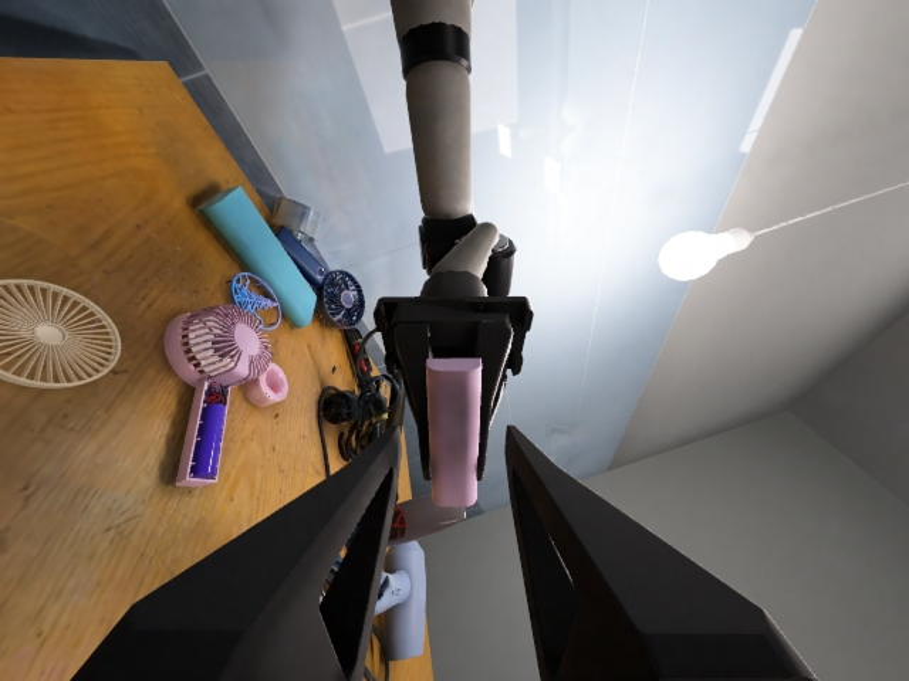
Alignment to the teal case at (242,231), two components please: lateral and vertical. In inches, please. Roughly is fine.
Answer: 9 inches left, then 2 inches up
In this image, is the navy handheld fan at (313,273) less than 8 inches from the tips of the fingers?
Answer: no
Distance and direction, both horizontal and vertical, from the gripper's aim to the beige round fan grille at (56,341), in inches? Roughly is fine.
Answer: 9 inches left, then 1 inch up
How should I move, left or right, to get my gripper in line with the pink handheld fan at (240,353)?
Answer: left
If I wanted my jaws lined up with the blue purple openwork ring at (253,298), how far would I slide sideways, in inches? Roughly is fine.
Answer: 9 inches left
how far do the fingers have to go forward to get to the beige round fan grille at (56,341)
In inches, please. Roughly is fine.
Answer: 2 inches
What's the left-right separation from the fingertips to pixel (142,185), in inches? Roughly is fine.
Answer: 10 inches left
sideways + vertical offset from gripper axis to pixel (31,64)
In inches, please. Roughly is fine.
Answer: 11 inches left, then 7 inches up
